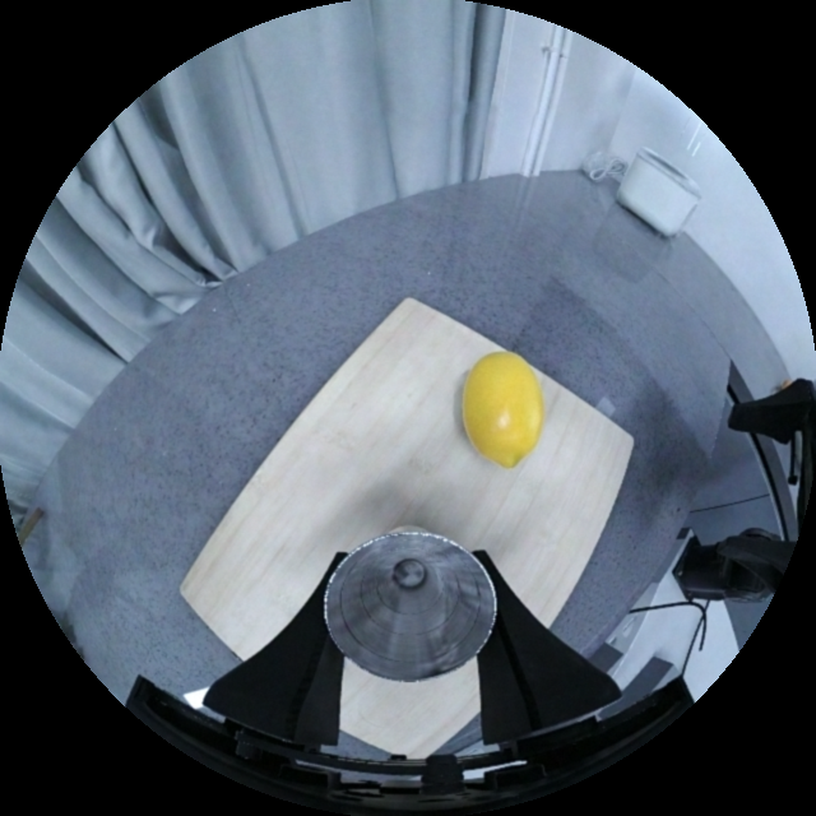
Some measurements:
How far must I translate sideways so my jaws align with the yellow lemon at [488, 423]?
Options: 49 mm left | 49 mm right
49 mm right
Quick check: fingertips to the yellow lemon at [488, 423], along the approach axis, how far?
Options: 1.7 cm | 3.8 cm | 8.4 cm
8.4 cm
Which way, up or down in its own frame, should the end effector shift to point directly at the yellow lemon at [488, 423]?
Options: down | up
up
